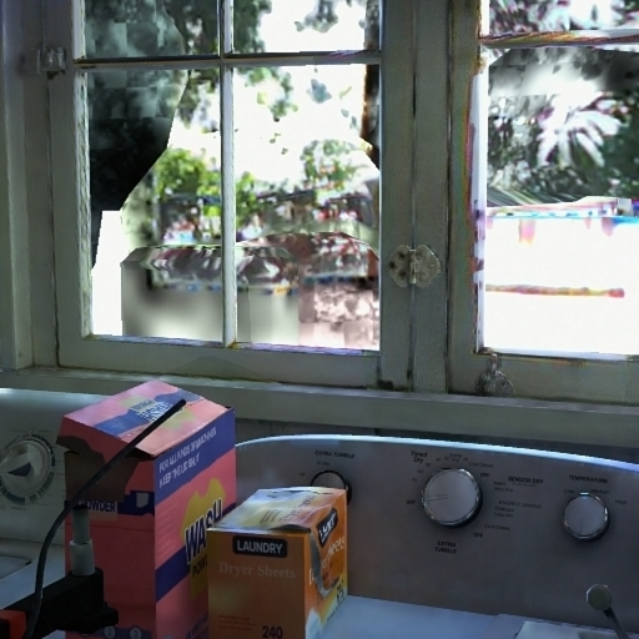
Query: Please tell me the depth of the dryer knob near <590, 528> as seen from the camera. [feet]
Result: 4 ft.
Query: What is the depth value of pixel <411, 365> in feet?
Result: 6 ft.
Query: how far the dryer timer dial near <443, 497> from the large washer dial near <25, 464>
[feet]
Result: 2 ft.
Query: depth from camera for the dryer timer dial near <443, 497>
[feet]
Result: 5 ft.
